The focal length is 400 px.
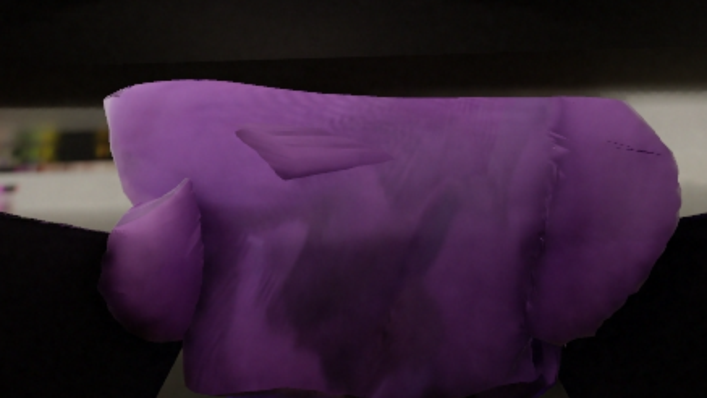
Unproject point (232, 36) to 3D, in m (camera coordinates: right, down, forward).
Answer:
(-0.035, -0.047, 0.116)

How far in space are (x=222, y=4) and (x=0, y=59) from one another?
0.079 meters

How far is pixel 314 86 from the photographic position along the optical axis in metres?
0.126

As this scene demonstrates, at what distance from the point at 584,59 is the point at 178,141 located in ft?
0.414

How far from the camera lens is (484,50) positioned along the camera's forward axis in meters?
0.126

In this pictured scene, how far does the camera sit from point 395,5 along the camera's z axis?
0.341 ft

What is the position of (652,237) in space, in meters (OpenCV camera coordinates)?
(0.029, 0.004, 0.038)

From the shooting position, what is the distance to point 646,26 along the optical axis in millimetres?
115

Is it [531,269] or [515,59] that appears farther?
[515,59]

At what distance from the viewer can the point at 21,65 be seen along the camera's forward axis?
0.129m

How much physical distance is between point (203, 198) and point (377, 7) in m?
0.074

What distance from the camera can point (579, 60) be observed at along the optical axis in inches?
4.94

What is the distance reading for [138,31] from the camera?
0.370 ft

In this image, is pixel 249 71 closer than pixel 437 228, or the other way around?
pixel 437 228

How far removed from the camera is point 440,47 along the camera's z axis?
123 mm
